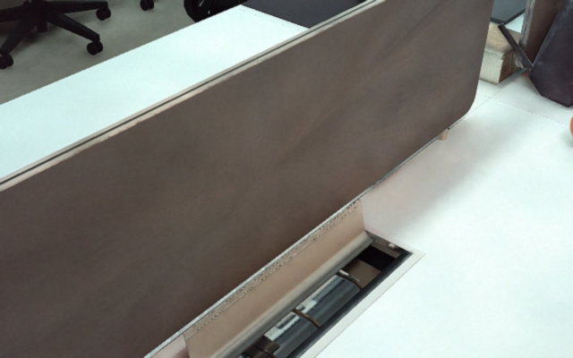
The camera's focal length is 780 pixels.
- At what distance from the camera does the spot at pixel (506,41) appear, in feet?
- 5.3 feet
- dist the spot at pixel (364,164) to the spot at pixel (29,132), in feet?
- 2.1 feet
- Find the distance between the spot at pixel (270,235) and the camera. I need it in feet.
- 3.5 feet
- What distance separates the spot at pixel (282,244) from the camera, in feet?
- 3.6 feet
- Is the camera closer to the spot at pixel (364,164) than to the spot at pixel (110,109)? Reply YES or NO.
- YES
